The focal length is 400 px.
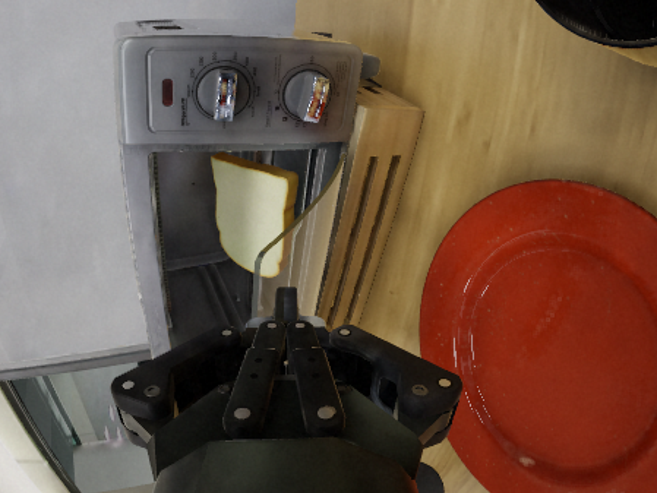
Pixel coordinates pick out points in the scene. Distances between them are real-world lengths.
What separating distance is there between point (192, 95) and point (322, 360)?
201 millimetres

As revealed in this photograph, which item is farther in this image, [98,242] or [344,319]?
[98,242]

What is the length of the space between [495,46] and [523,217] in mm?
125

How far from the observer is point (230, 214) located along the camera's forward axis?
0.45 meters

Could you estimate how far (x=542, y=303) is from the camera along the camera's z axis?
0.25 meters

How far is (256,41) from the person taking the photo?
0.783 feet

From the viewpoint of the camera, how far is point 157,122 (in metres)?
0.25

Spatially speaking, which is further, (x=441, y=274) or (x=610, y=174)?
(x=441, y=274)

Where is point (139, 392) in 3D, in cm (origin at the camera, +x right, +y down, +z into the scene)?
(-6.2, 5.0, 11.7)

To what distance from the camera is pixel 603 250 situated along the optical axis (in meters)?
0.20

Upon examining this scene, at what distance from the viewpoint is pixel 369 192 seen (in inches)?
13.99

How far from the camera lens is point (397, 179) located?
14.22 inches

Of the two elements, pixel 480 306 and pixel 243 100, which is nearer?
pixel 243 100

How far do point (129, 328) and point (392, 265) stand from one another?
69.6 cm

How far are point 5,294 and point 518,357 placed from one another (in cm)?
90.3

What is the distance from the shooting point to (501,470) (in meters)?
0.28

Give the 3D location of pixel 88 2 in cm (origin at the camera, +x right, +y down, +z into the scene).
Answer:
(-39.1, -41.3, 49.4)

